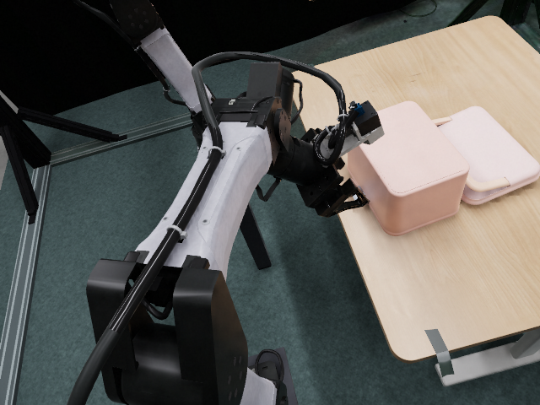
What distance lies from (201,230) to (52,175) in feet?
6.37

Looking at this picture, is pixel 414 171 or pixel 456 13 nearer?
pixel 414 171

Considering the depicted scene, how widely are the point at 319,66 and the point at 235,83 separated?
1.08m

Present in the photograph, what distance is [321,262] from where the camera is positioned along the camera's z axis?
1443 millimetres

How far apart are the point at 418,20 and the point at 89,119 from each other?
71.98 inches

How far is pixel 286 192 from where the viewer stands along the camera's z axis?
1652 mm

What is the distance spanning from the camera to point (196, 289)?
255 millimetres

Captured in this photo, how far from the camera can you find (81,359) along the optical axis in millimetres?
1393

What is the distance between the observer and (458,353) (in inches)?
47.03

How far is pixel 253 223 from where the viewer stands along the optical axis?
123.3cm

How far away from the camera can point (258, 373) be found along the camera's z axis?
0.65 meters

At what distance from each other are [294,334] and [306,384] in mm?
154

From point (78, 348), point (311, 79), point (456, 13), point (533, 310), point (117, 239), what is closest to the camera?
point (533, 310)

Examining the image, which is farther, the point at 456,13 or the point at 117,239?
the point at 456,13

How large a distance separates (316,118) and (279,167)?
0.54 m

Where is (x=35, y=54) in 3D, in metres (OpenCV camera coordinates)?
(-1.116, -0.706, 1.945)

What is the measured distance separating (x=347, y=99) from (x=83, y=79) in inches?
64.49

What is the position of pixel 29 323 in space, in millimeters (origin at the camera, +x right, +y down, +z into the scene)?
(-888, 448, 1509)

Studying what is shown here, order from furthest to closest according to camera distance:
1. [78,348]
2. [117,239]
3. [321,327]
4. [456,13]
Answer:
[456,13]
[117,239]
[78,348]
[321,327]

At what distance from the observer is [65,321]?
58.55 inches

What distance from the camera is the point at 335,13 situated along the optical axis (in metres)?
2.17

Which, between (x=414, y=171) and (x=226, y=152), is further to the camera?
(x=414, y=171)

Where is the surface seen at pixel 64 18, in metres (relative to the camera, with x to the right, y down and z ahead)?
(-0.933, -0.833, 1.852)
